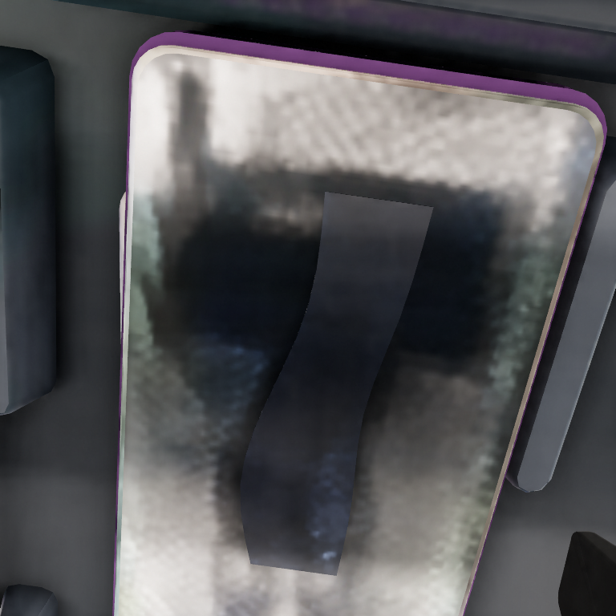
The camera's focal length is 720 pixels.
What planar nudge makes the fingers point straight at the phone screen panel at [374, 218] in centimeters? Right 1.6cm, up 4.5cm.
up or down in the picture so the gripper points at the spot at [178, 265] Up.
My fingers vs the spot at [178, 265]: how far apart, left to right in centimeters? Left 1.7cm.
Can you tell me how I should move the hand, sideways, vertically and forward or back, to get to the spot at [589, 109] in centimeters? Right 4.9cm, up 6.2cm, forward 2.9cm.
